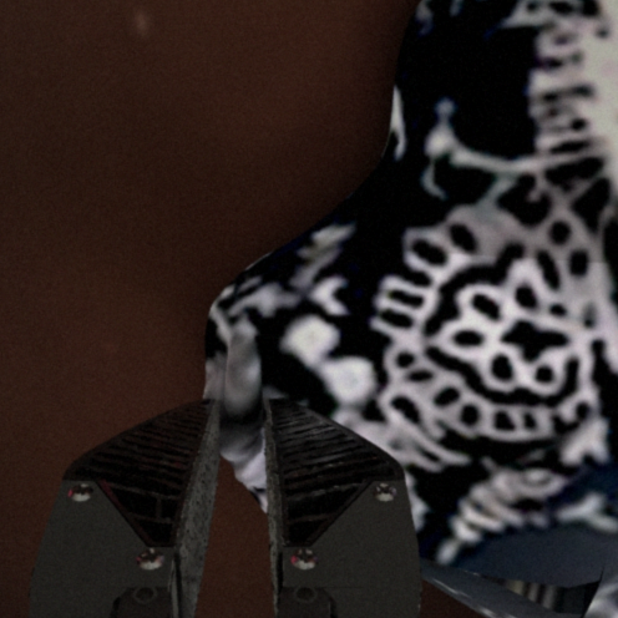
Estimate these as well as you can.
1. How far apart are the spot at pixel x=530, y=598 and the spot at pixel x=389, y=338 in real space, point to point?
~84 mm
2. Please tell me whether the spot at pixel x=359, y=292 or the spot at pixel x=111, y=427 is farther from the camera.
the spot at pixel x=111, y=427
3. Depth check: is the spot at pixel x=389, y=338 in front of the spot at pixel x=40, y=503 from the camera's point of view? (yes/no)
yes
